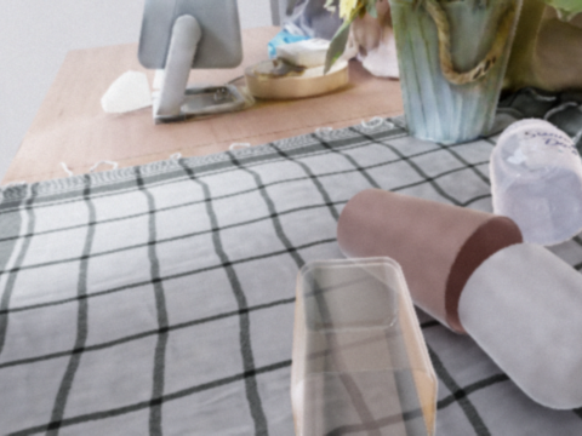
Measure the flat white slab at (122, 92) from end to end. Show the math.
Real size ≈ 7.7 cm
Opposite edges: (100, 98), (149, 86)
Apparent size = sqrt((149 - 100)^2 + (98 - 86)^2) = 50 px
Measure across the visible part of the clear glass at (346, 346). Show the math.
Real size ≈ 6.2 cm
Opposite edges: (293, 346), (426, 346)
Apparent size = 426 - 293 = 133 px
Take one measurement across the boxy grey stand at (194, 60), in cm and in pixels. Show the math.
Real size ≈ 14.6 cm
Opposite edges: (139, 63), (243, 58)
Apparent size = sqrt((243 - 139)^2 + (63 - 58)^2) = 104 px
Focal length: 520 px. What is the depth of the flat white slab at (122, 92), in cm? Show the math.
Distance from the camera = focal length * real size / apparent size = 520 * 7.7 / 50 = 80.1 cm
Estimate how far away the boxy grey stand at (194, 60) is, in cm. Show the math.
Distance from the camera = focal length * real size / apparent size = 520 * 14.6 / 104 = 73.0 cm
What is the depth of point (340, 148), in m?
0.612
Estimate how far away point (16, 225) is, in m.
0.493
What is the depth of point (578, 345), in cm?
23.3
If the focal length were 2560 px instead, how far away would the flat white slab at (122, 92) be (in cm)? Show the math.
Distance from the camera = focal length * real size / apparent size = 2560 * 7.7 / 50 = 394.2 cm
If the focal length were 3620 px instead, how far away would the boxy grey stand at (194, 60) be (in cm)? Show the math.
Distance from the camera = focal length * real size / apparent size = 3620 * 14.6 / 104 = 508.2 cm
